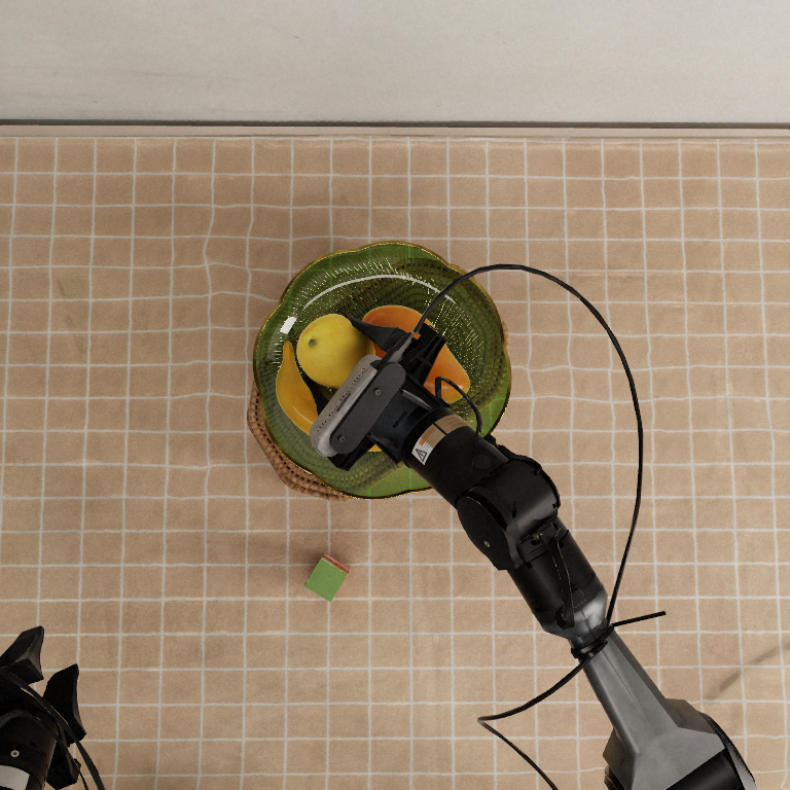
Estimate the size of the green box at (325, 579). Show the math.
Real span ≈ 3.7 cm
Edges: (317, 594), (335, 564)
Span in the image = √((335 - 317)² + (594 - 564)²) = 35 px
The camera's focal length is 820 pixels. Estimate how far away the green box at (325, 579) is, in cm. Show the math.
Distance = focal length · real span / span in the image = 820 · 3.7 / 35 = 86.7 cm
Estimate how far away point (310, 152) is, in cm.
100.2
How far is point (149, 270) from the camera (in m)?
0.98
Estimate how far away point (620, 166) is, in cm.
100.7
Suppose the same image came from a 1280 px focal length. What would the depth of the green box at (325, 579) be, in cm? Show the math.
Distance = focal length · real span / span in the image = 1280 · 3.7 / 35 = 135.3 cm
